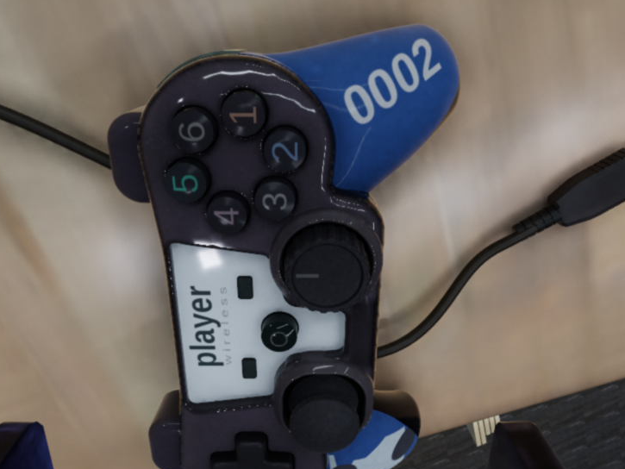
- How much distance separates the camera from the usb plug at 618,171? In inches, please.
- About 6.2 inches from the camera.
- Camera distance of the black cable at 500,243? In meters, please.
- About 0.166 meters.
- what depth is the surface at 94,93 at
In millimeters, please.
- About 141 millimeters from the camera.
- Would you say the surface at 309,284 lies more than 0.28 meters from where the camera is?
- No
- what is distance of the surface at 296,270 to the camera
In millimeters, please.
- The depth is 112 millimeters.
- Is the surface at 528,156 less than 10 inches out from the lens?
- Yes
